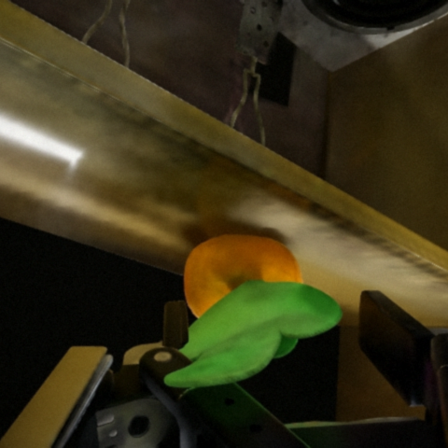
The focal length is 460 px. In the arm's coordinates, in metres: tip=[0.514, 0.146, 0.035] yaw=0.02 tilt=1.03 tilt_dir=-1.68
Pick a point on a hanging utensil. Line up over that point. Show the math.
Hanging utensil: pixel (126, 65)
Going straight down, the gripper lands at: (277, 241)
Error right in the picture: about -0.079 m
Error up in the picture: about -0.020 m, ignoring height (the point only appears above the landing spot because of the viewpoint)
Picture right, in the arm's axes = (cos(yaw), sin(yaw)) = (cos(0.02), sin(0.02)) = (1.000, 0.020)
Picture up, in the arm's axes = (-sin(yaw), cos(yaw)) = (-0.020, 1.000)
Move = error right * picture right + error up * picture up = -0.079 * (1.000, 0.020) + (-0.020) * (-0.020, 1.000) = (-0.079, -0.022) m
New position = tip + move = (0.514, 0.146) + (-0.079, -0.022) = (0.435, 0.124) m
Length of the move = sqrt((-0.079)^2 + (-0.022)^2) = 0.082 m
Lined up before moving (within 0.02 m)? 0.082 >= 0.02, so no
